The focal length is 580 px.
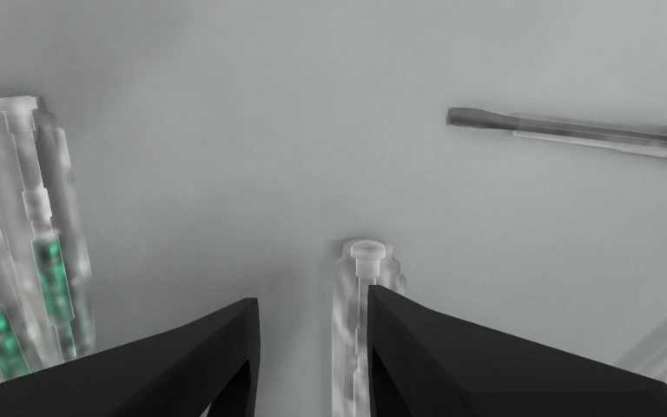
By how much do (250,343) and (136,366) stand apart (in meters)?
0.05

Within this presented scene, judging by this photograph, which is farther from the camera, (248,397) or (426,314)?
(248,397)

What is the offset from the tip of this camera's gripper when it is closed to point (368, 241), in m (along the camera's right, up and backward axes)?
(0.013, 0.015, -0.024)

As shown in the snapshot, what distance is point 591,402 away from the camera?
46 mm

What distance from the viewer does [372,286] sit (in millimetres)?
117

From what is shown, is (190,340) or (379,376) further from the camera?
(379,376)

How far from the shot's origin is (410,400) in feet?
0.23

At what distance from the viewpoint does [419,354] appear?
6.4 cm

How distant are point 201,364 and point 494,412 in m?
0.04

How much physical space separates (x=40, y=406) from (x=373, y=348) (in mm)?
67

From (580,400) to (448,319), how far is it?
34 millimetres

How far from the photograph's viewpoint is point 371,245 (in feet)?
0.47

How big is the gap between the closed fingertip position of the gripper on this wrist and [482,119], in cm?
6.6

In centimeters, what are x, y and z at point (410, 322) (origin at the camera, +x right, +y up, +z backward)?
(1.0, -1.5, -7.7)

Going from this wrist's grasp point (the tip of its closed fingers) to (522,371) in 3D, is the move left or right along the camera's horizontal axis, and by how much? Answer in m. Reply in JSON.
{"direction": "right", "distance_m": 0.022}

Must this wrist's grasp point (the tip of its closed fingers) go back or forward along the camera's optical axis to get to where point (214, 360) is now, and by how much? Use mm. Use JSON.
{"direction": "back", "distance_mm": 41}

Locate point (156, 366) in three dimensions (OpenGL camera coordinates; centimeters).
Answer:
(-2.0, -1.8, -6.6)

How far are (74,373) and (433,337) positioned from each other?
0.132 feet

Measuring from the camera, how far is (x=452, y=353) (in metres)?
0.06

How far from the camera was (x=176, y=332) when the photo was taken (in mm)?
85

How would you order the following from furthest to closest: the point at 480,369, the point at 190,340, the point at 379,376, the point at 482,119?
the point at 482,119
the point at 379,376
the point at 190,340
the point at 480,369

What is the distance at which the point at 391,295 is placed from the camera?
0.10m

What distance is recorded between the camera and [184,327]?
0.288 ft

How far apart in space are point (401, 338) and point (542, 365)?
0.02m

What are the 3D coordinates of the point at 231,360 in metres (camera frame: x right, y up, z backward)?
(-0.017, -0.025, -0.094)

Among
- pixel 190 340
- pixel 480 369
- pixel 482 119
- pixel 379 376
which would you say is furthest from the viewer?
pixel 482 119

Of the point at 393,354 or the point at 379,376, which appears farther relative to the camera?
the point at 379,376
